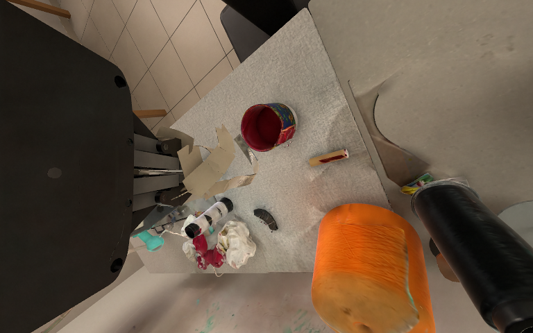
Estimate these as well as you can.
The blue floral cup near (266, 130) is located 21.6 centimetres from the end effector's fingertips.
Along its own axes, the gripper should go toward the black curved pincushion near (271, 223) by 4.3 centimetres to the right and 13.6 centimetres down.
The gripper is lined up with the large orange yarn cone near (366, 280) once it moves 17.8 centimetres to the right and 12.6 centimetres down.
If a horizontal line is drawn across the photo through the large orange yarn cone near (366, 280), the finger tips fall above it.
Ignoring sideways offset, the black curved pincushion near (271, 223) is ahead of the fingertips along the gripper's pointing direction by 31.1 centimetres.
